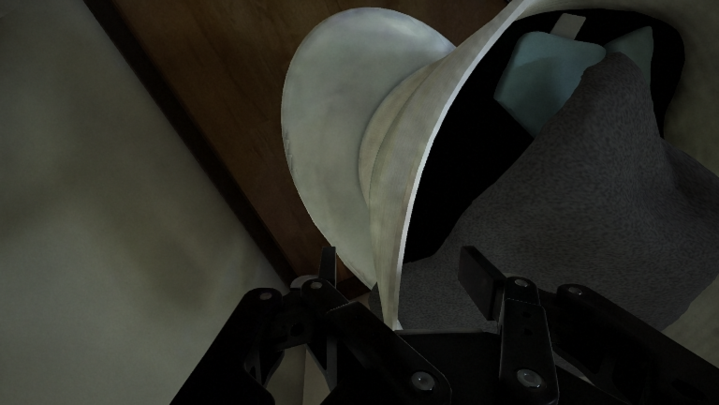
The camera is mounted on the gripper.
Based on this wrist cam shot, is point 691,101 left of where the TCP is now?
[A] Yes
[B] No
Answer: B
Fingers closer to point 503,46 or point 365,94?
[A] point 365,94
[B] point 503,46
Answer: B
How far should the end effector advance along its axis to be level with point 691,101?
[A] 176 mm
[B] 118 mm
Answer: B
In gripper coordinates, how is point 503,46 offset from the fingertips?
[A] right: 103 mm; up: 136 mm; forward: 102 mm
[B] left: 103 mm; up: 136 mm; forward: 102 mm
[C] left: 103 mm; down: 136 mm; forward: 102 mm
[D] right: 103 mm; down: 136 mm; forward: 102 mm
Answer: A
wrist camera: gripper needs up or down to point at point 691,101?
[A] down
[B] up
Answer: B
